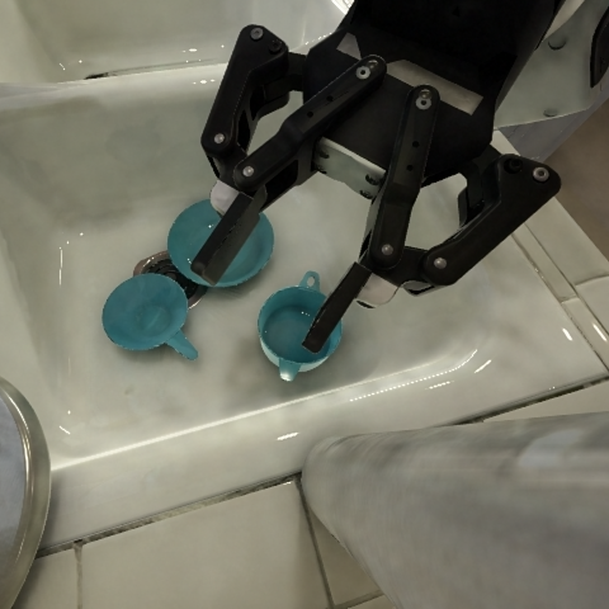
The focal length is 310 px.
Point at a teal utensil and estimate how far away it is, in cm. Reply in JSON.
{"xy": [124, 320], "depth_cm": 38.5}
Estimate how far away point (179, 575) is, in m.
0.145
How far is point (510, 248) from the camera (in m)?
0.229
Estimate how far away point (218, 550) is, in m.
0.150
